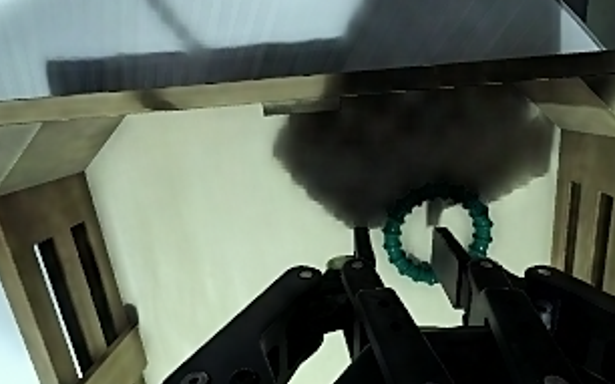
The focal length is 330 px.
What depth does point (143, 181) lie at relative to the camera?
19.8cm

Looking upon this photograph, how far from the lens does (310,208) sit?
192 mm

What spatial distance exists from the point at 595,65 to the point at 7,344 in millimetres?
357

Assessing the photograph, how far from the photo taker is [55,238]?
7.07 inches

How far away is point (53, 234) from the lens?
17.9 cm

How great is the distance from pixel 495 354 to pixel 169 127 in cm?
17.9

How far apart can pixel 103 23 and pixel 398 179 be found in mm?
173

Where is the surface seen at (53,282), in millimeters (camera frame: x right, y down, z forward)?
(-123, 44, 186)

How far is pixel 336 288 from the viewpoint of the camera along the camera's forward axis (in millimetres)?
114

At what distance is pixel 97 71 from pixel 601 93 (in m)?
0.23

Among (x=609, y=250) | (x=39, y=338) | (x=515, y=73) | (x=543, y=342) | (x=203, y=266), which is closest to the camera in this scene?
(x=543, y=342)

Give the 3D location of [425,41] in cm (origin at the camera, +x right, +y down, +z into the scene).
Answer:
(6.3, -8.0, 16.2)

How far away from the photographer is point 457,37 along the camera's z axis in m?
0.16

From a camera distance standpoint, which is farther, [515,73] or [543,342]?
[515,73]

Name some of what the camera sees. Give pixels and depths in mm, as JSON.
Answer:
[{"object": "green ring", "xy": [398, 210], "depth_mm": 177}]

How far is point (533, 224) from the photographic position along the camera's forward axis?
180mm

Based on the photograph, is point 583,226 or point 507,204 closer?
point 583,226

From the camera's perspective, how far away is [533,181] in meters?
0.17
